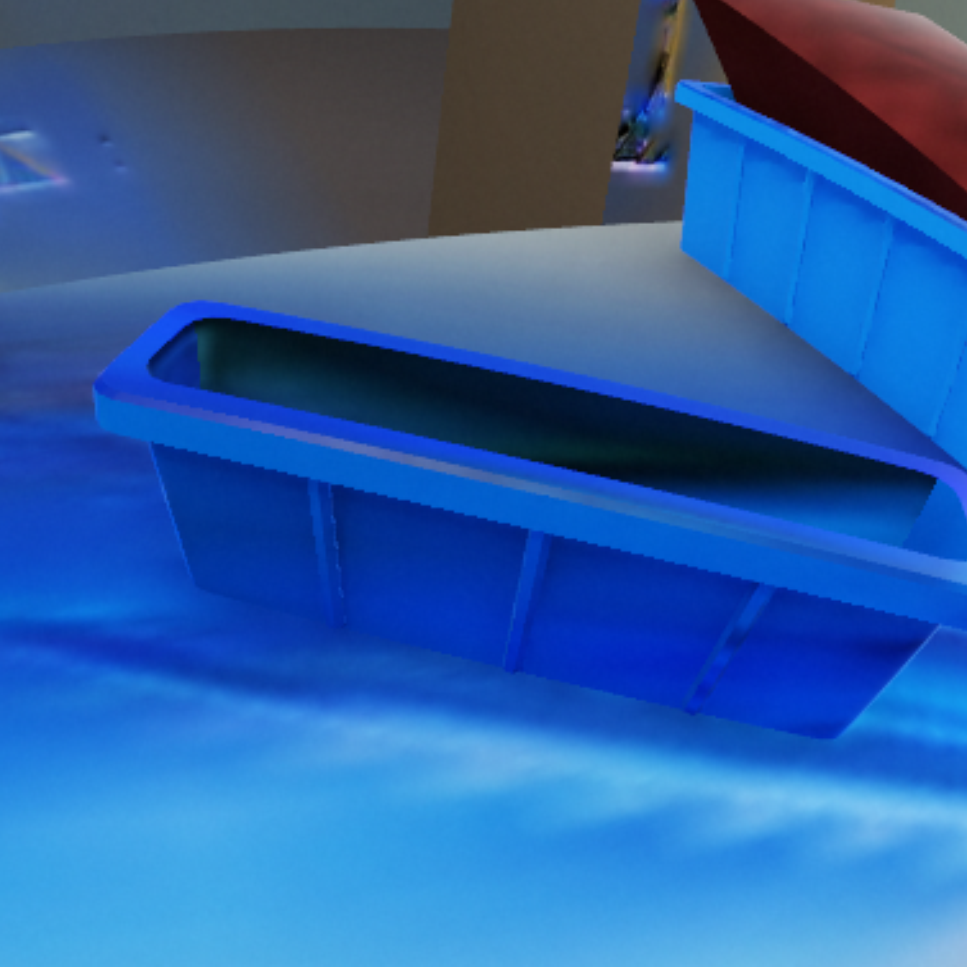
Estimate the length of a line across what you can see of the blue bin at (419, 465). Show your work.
Physical size ~ 5.0 cm
Edges: (511, 674), (580, 374)
Size in the image = sqrt((580 - 511)**2 + (674 - 374)**2) = 308 px
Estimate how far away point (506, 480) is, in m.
0.13
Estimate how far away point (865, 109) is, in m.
0.25
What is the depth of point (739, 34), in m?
0.28
